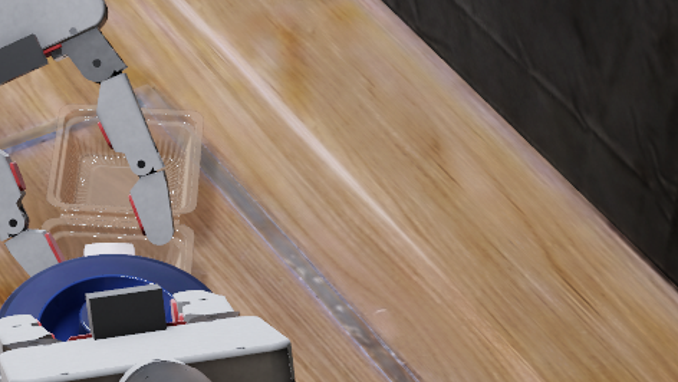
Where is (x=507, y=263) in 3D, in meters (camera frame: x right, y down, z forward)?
(0.146, 0.063, 1.981)

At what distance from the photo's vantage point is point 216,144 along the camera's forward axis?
2.070m

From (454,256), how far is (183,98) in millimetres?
311

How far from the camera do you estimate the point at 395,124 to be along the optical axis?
210.7cm

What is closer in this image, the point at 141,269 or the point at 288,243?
the point at 141,269

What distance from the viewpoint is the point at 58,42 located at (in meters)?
1.603

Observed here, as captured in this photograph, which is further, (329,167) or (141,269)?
(329,167)

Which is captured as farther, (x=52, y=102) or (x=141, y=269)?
(x=52, y=102)

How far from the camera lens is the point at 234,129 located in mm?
2086

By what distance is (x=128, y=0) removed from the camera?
7.270ft

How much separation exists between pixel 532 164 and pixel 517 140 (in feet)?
0.113

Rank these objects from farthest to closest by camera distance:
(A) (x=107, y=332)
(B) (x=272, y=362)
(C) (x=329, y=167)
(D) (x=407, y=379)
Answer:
(C) (x=329, y=167)
(D) (x=407, y=379)
(A) (x=107, y=332)
(B) (x=272, y=362)

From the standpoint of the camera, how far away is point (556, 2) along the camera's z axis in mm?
1994

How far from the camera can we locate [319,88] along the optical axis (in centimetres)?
213.8

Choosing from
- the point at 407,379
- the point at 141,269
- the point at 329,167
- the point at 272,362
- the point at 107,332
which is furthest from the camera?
the point at 329,167

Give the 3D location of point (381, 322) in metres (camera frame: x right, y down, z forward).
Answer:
(0.035, 0.110, 1.918)

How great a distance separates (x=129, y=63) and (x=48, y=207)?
0.688 feet

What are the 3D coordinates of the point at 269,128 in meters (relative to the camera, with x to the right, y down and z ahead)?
(-0.063, -0.057, 2.091)

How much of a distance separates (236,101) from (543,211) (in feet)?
1.001

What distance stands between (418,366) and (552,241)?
0.198 meters

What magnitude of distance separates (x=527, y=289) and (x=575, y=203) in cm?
12.2

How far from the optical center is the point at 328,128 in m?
2.097

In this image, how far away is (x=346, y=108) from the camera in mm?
2119
